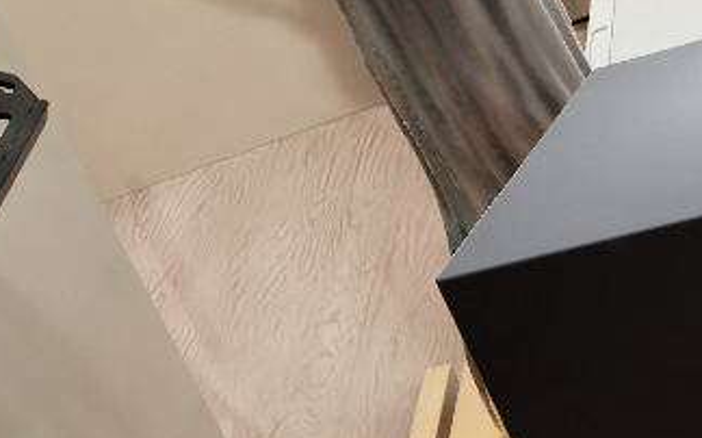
**Question:** Range to the dark box @ 681,215?
**Answer:** 0.83 meters.

**Question:** How far from the camera would you say the point at 614,308 is?
**Answer:** 0.85 meters.

**Question:** Guess how far the point at 499,72 is from the lens.
**Answer:** 1.04 meters.

**Question:** Distance of the point at 683,332 from the lens?
**Answer:** 0.85 meters.

**Question:** Say the depth of the point at 59,211.
**Answer:** 2.67 meters.

**Question:** Please report the distance between the lens and the point at 287,371.
**Answer:** 3.02 meters.

**Question:** In this picture, how far from the camera is the point at 11,196?
**Answer:** 2.57 meters.

